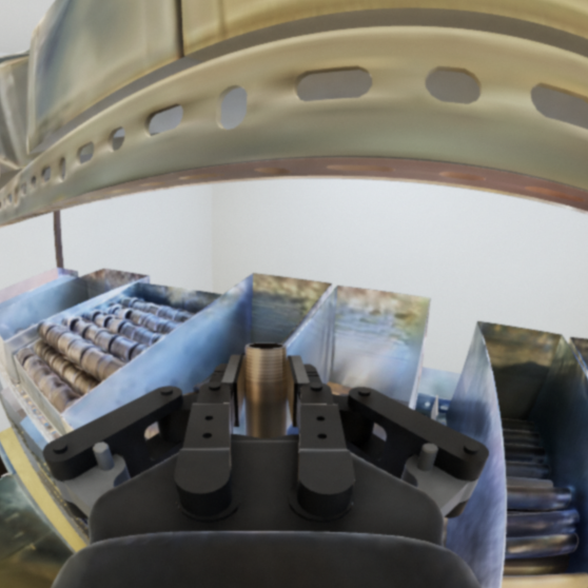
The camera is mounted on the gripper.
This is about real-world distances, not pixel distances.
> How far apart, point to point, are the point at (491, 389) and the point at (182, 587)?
269 millimeters
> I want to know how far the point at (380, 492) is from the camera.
57 millimeters
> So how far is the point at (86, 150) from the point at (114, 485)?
169 millimeters
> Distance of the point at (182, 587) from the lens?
16 millimeters
